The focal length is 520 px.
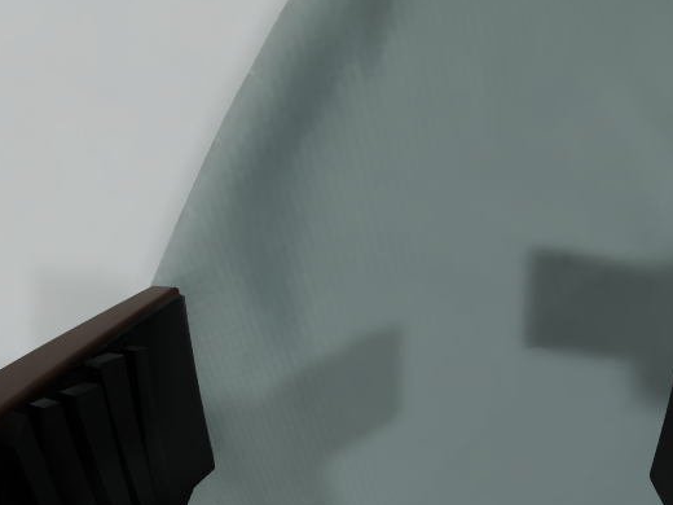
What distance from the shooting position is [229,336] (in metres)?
0.137

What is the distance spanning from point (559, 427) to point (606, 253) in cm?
5.5

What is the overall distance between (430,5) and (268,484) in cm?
14.2

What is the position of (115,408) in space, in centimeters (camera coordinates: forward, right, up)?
(4.6, -2.2, -1.5)

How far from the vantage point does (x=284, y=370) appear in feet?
0.455

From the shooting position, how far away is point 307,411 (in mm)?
141

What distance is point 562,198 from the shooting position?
120mm

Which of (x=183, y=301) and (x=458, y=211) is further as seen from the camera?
(x=458, y=211)

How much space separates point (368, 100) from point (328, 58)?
0.045 ft

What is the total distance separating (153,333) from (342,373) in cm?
8.7

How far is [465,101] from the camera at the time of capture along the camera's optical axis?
0.117m

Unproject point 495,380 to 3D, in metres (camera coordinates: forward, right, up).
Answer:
(0.134, 0.043, -0.035)

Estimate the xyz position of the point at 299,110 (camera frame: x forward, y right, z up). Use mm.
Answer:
(119, -9, 33)

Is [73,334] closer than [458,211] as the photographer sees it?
Yes

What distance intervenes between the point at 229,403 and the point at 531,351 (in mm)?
86

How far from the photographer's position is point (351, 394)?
13.9cm

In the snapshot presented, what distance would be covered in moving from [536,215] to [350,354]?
0.198 feet

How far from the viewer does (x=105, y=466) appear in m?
0.044

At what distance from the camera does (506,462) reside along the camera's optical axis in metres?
0.141

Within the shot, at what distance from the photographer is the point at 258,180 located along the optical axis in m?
0.124
